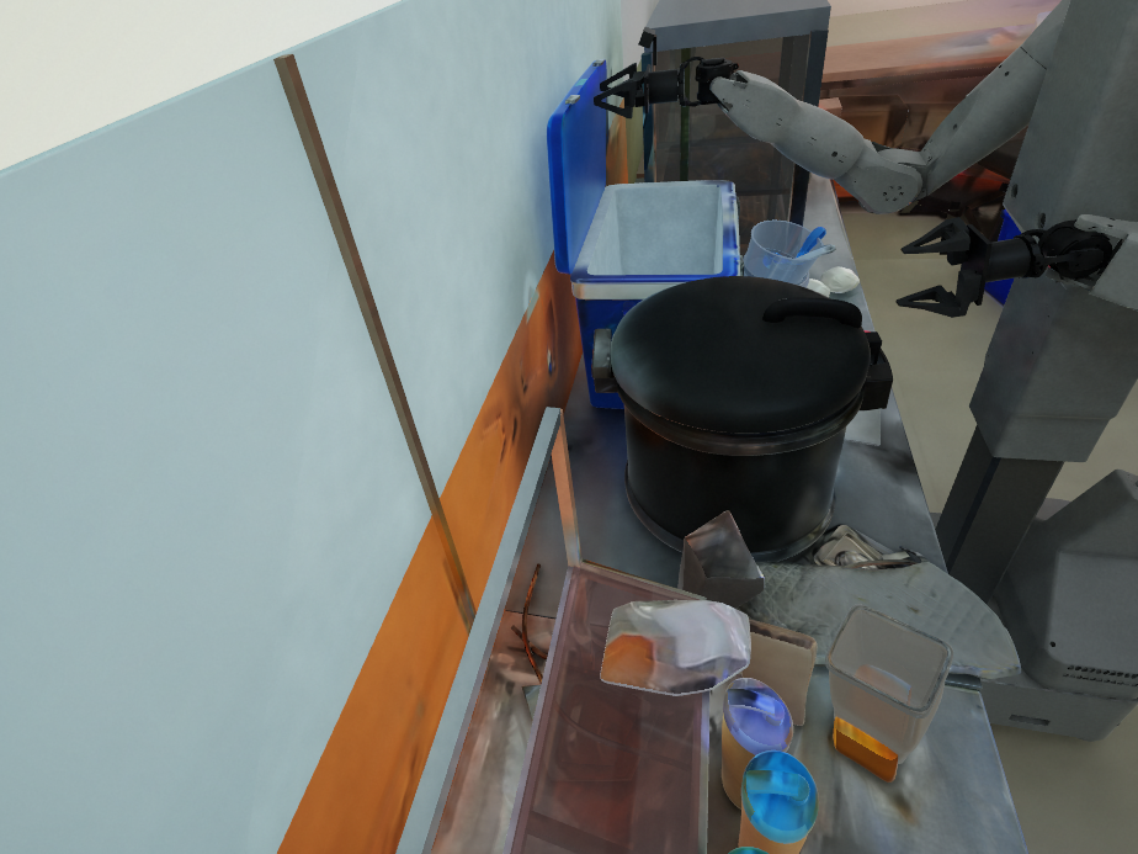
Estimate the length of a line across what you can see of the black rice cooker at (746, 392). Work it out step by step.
Actual size ≈ 49.1 cm
Edge pixels: (711, 277), (796, 554)
Apparent size = √((796 - 711)² + (554 - 277)²) = 290 px
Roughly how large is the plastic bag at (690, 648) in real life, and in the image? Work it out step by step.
Actual size ≈ 17.1 cm
Edge pixels: (605, 648), (750, 648)
Apparent size = 750 - 605 = 145 px
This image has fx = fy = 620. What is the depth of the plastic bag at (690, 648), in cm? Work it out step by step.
Distance = focal length · actual size / apparent size = 620 · 17.1 / 145 = 73.1 cm
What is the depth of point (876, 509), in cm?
113.0
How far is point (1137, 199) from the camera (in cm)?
90.6
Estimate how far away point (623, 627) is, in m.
0.741
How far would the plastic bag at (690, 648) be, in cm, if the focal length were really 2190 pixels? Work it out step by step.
Distance = focal length · actual size / apparent size = 2190 · 17.1 / 145 = 258.3 cm
